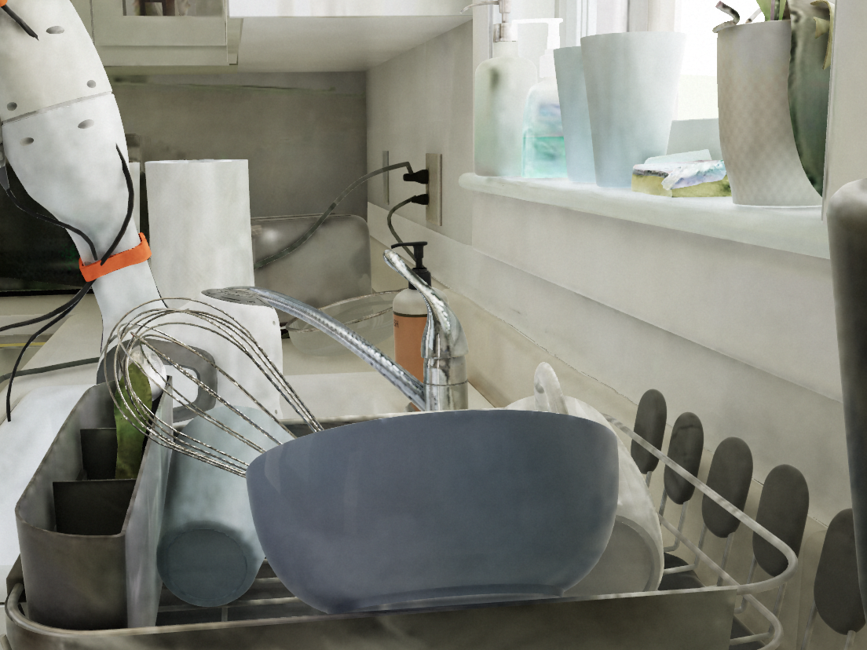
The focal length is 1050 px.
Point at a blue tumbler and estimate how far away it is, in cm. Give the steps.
Position in the image: (643, 100)
Edge pixels: (588, 109), (673, 109)
Size in pixels = 673 - 588 = 85 px
Actual size: about 7.1 cm
Distance = focal length * actual size / size in pixels = 1050 * 7.1 / 85 = 87.7 cm
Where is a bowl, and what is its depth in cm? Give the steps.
Position in the image: (532, 478)
Edge pixels: (253, 522), (618, 496)
Size in pixels = sqrt((618 - 253)^2 + (522 - 496)^2) = 366 px
Actual size: about 15.2 cm
Distance = focal length * actual size / size in pixels = 1050 * 15.2 / 366 = 43.6 cm
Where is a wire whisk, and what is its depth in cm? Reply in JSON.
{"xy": [197, 454], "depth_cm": 53.9}
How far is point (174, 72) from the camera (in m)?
2.411
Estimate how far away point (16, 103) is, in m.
0.901
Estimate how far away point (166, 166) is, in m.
1.312
